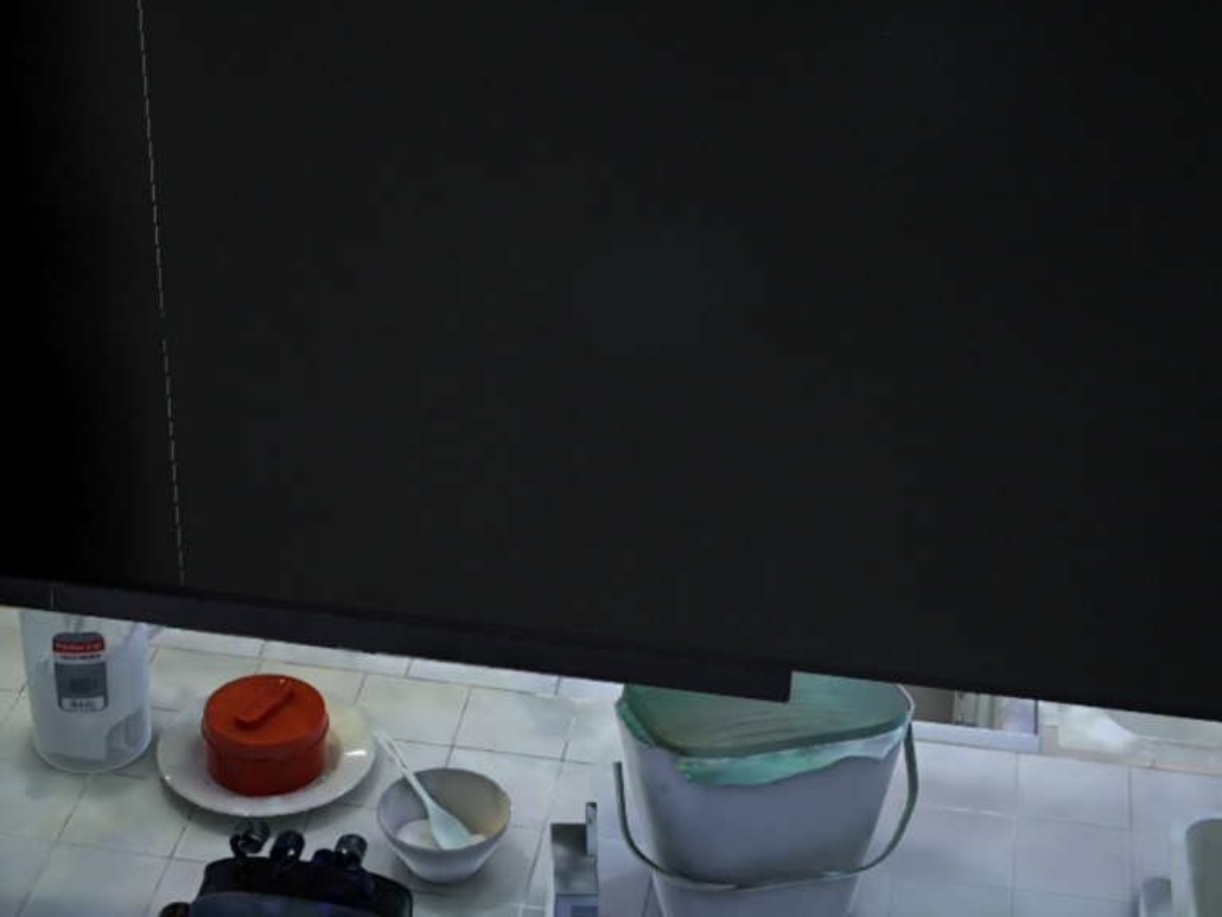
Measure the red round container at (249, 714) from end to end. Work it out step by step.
Actual span ≈ 11.8 cm
Edges: (203, 734), (327, 734)
Span in pixels = 327 - 203 = 124 px
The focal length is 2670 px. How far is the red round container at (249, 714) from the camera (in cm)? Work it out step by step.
Depth = focal length · actual span / span in pixels = 2670 · 11.8 / 124 = 254.1 cm
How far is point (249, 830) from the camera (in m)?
2.160
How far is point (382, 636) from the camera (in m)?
2.001
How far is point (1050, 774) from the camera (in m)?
2.665
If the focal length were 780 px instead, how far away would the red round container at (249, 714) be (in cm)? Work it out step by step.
Depth = focal length · actual span / span in pixels = 780 · 11.8 / 124 = 74.2 cm
